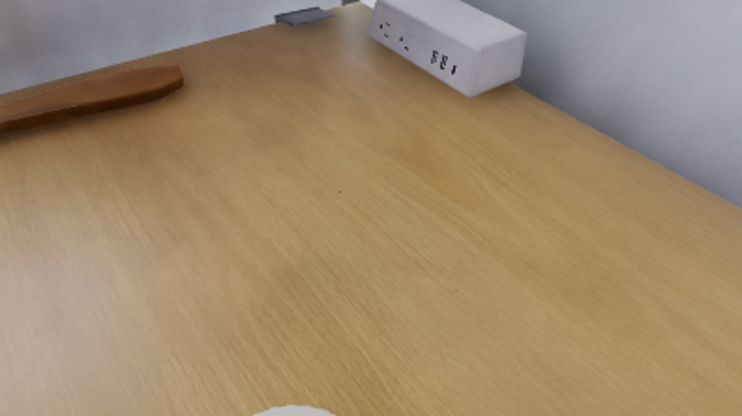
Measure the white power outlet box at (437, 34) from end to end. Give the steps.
Actual size ≈ 19.6 cm
Endpoints: (375, 3), (520, 76)
Size in the image = √((520 - 375)² + (76 - 3)²) = 162 px
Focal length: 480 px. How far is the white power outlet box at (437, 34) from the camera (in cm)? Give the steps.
Depth = focal length · actual size / size in the image = 480 · 19.6 / 162 = 58.1 cm
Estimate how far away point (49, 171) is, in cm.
43.5
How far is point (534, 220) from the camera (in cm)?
40.1
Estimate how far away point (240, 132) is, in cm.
48.0
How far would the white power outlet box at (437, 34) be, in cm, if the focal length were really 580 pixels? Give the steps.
Depth = focal length · actual size / size in the image = 580 · 19.6 / 162 = 70.2 cm
